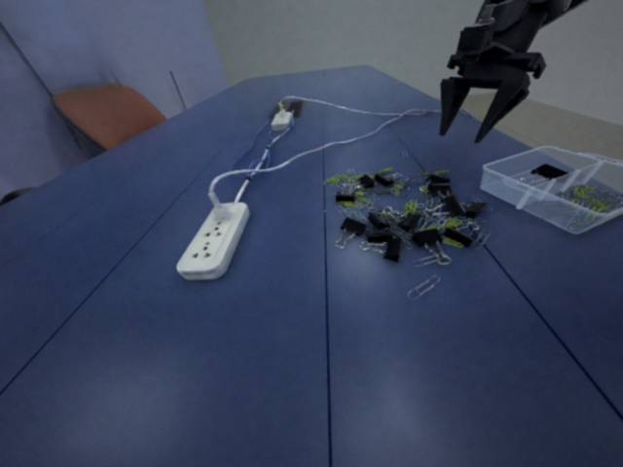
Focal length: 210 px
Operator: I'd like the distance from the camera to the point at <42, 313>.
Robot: ~25.5 cm
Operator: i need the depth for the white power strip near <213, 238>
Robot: ~29.5 cm
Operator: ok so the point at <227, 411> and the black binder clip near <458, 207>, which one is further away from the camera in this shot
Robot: the black binder clip near <458, 207>
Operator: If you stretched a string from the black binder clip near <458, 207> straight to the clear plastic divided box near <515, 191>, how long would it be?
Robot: ~8.6 cm
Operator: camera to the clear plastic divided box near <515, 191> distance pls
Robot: ~30.5 cm
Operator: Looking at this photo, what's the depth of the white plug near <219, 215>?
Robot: ~32.2 cm
